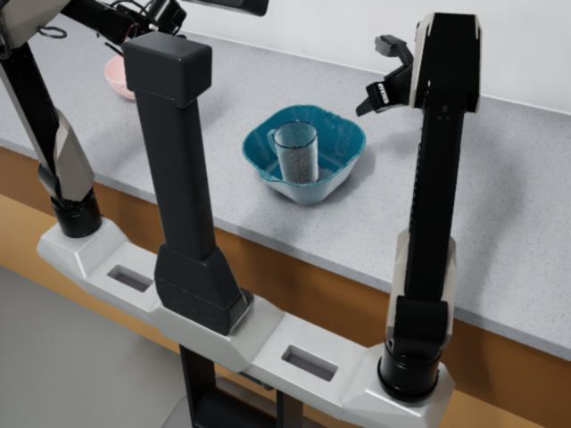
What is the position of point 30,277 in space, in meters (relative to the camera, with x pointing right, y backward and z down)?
(-0.960, -2.218, 0.240)

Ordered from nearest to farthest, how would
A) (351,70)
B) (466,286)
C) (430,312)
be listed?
(430,312)
(466,286)
(351,70)

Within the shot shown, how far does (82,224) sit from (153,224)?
0.259 m

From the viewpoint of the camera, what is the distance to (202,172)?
76.6 centimetres

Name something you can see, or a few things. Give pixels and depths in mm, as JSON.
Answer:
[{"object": "clear blue cup", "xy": [297, 159], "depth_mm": 1113}]

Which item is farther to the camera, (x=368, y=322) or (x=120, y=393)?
(x=120, y=393)

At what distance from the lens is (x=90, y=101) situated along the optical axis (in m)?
1.481

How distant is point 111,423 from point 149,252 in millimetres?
917

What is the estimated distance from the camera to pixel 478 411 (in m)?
1.195

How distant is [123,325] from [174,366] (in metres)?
0.256

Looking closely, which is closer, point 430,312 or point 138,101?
point 138,101

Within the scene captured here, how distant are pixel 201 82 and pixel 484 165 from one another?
0.699 m

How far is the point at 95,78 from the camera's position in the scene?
1.550 m

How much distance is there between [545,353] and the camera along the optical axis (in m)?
0.951

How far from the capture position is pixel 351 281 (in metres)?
1.092

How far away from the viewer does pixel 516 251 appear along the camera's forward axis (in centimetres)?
102.3

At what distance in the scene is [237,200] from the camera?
118.5 cm

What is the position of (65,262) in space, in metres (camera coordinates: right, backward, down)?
(-0.416, -1.113, 0.092)
